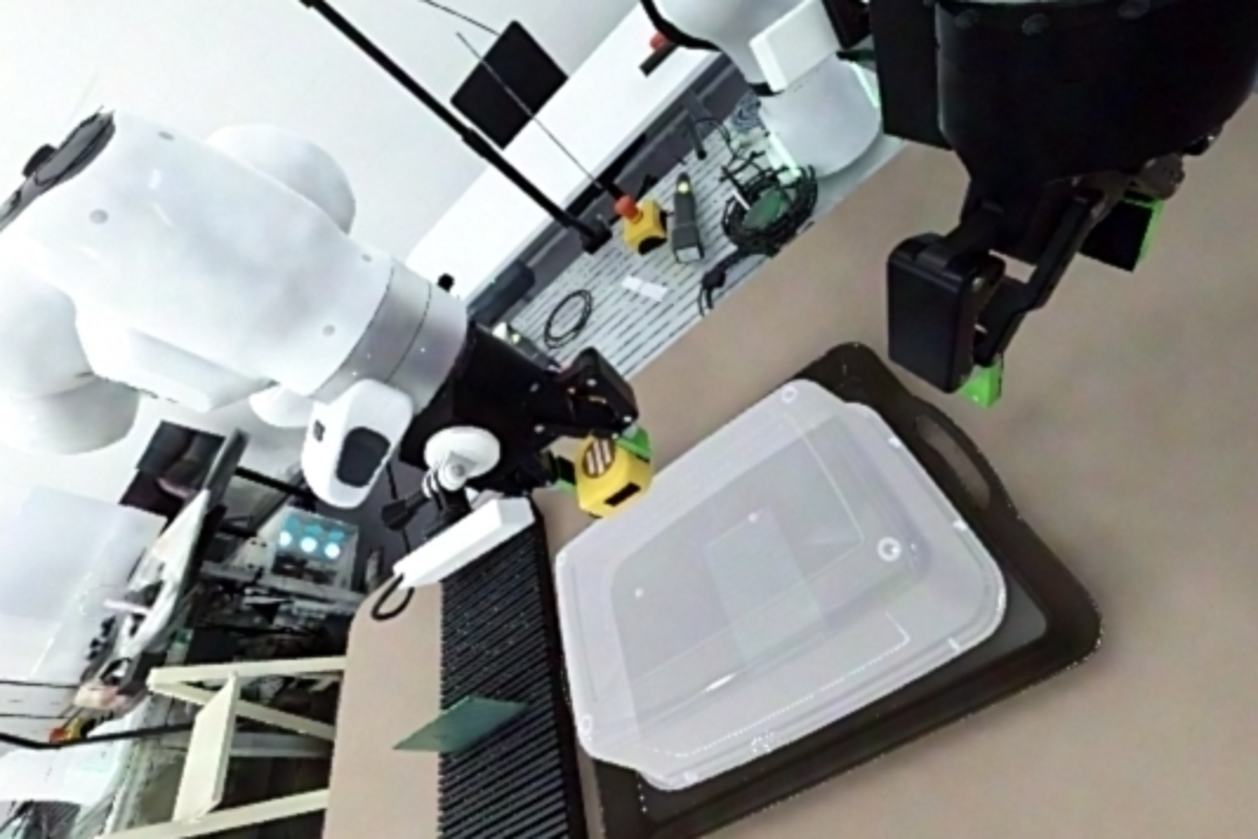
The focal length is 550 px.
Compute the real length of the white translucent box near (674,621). ~31.5 cm
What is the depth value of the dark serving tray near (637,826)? ~44.3 cm
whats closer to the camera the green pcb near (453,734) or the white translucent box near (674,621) the white translucent box
